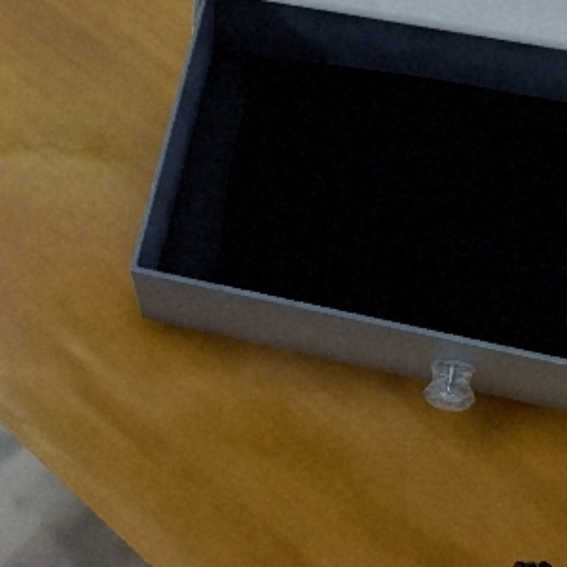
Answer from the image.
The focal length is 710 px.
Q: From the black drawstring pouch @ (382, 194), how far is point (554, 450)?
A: 12.2 cm.
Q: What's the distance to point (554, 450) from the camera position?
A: 29.2 cm.
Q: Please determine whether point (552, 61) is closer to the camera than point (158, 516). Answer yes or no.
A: No.
